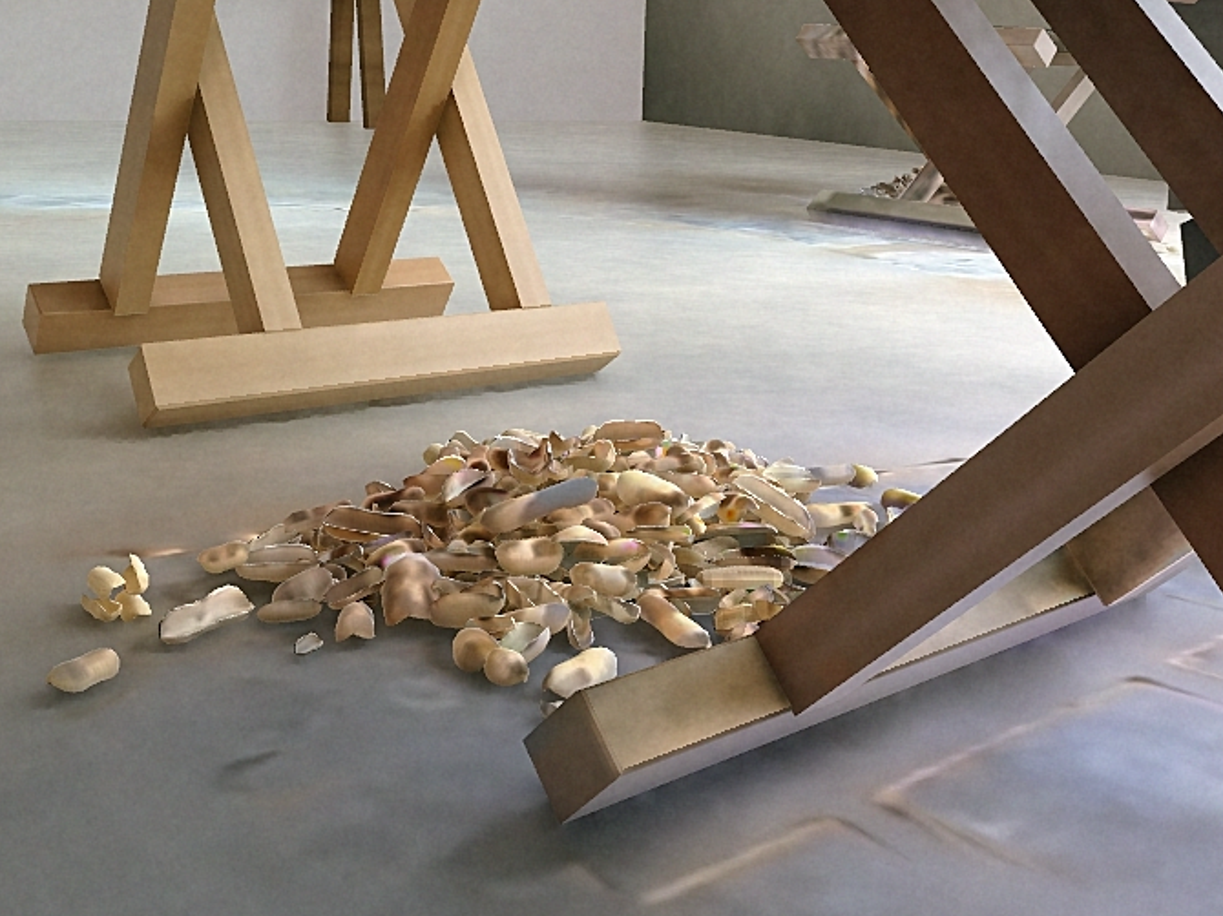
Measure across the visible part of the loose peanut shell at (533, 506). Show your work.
True size: about 4.9 cm
Endpoints: (482, 524), (598, 485)
Apparent size = sqrt((598 - 482)^2 + (524 - 485)^2) = 122 px
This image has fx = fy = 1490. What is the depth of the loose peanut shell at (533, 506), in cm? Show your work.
Distance = focal length * true size / apparent size = 1490 * 4.9 / 122 = 59.8 cm
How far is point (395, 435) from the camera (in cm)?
80.9
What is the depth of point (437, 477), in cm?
63.6
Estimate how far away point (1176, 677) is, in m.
0.525
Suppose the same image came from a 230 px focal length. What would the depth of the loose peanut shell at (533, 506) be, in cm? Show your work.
Distance = focal length * true size / apparent size = 230 * 4.9 / 122 = 9.2 cm
